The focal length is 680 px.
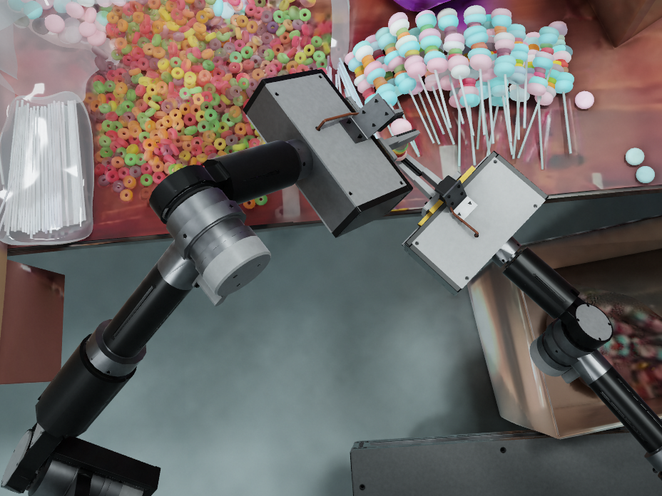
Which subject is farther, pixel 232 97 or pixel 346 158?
pixel 232 97

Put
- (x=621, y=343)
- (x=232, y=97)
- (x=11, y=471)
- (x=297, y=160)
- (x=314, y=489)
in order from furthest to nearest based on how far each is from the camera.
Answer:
(x=314, y=489) > (x=621, y=343) > (x=232, y=97) > (x=11, y=471) > (x=297, y=160)

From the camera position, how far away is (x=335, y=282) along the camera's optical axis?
156.6cm

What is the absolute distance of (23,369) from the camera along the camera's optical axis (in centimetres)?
100.7

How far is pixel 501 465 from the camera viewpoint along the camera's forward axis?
1118mm

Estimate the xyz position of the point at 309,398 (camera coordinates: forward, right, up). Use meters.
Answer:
(1.527, -0.049, -0.337)

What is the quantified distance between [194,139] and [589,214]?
978 mm

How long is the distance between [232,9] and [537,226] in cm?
88.4

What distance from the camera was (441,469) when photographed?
1125 millimetres

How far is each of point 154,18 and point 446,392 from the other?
3.222ft

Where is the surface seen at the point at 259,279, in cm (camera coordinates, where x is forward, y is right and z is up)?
(158.3, -16.7, -7.2)

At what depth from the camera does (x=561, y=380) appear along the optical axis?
1.48m

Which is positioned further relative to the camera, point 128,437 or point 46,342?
point 128,437

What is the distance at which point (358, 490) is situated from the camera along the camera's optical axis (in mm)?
1131

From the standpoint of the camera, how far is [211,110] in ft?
3.14

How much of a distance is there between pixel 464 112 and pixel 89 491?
658mm

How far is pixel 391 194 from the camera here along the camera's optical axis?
61.9 centimetres
